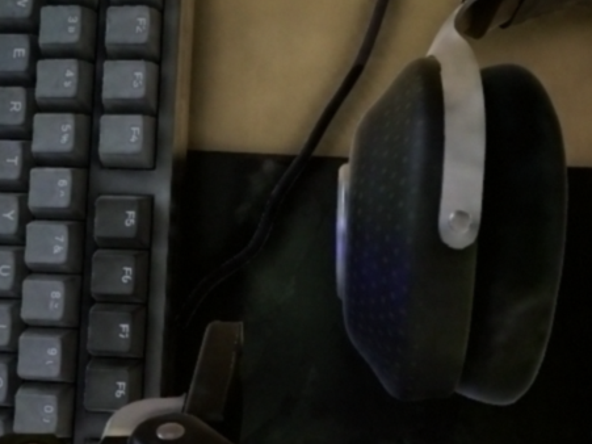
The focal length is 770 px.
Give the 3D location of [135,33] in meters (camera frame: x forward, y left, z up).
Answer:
(0.268, 0.055, 0.065)

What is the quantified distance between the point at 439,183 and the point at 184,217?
0.129 meters

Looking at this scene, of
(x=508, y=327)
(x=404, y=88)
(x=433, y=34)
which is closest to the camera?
(x=508, y=327)

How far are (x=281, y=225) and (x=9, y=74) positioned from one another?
0.112 meters

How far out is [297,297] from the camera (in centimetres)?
29.6

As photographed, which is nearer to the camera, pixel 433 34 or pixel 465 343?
pixel 465 343

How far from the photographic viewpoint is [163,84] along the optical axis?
0.278 m

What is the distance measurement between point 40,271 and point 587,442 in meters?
0.212

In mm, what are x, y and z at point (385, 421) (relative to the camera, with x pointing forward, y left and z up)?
(291, -34, -76)

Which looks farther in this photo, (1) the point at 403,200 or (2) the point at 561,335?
(2) the point at 561,335

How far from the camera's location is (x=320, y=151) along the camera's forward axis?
305 millimetres

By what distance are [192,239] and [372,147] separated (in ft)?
0.341

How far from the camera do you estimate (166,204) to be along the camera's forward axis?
273 millimetres

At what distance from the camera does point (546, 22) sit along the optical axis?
30.9 cm

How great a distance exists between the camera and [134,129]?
26.4cm

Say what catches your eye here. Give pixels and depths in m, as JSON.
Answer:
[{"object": "dark cable", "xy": [326, 120], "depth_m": 0.297}, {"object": "black headphones", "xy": [420, 284], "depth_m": 0.199}]

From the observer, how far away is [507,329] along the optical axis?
201 mm

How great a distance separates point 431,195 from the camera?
19.8 cm
